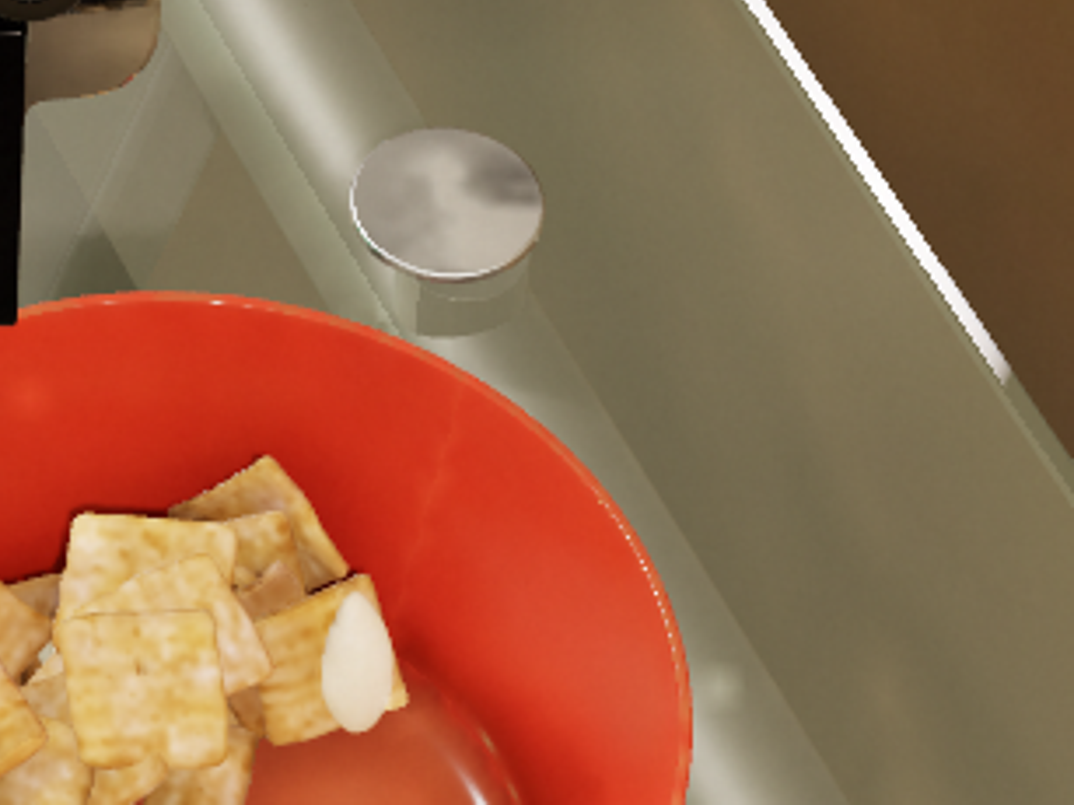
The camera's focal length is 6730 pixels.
Tell me how wide the cereal square at column 176, row 677 is.

26 mm.

Estimate the distance from the camera to the cereal square at column 176, row 677.

813 mm.

